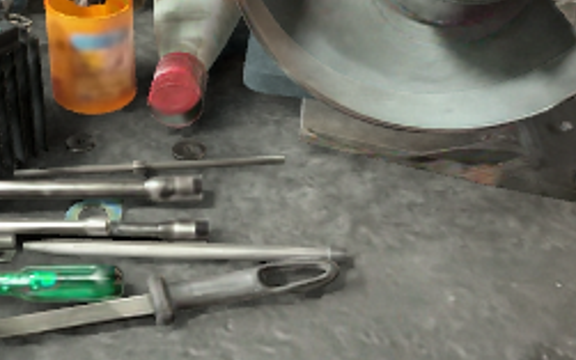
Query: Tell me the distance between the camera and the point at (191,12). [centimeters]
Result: 57.7
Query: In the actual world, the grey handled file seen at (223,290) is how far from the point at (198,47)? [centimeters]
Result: 21.6
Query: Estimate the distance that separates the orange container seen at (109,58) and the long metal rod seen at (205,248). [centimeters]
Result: 16.9
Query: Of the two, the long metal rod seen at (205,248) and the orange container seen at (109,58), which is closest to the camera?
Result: long metal rod
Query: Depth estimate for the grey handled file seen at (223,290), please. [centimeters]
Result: 40.4
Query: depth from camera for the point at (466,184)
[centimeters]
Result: 50.9
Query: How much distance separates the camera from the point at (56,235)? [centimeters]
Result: 44.3
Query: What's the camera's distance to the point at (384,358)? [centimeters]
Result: 39.6
